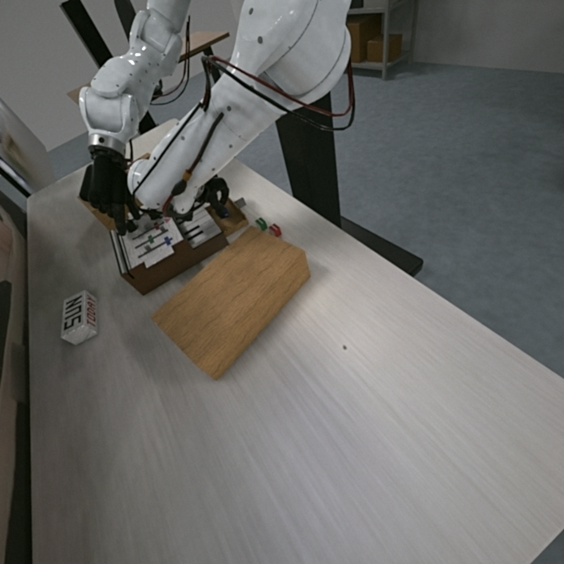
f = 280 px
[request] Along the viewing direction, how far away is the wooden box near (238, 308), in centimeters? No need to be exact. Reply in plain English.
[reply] 47 cm or so.
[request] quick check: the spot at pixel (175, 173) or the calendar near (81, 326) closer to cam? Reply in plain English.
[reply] The spot at pixel (175, 173), it seems.
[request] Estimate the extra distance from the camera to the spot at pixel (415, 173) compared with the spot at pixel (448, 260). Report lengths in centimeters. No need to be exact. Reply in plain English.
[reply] Depth difference is 44 cm.
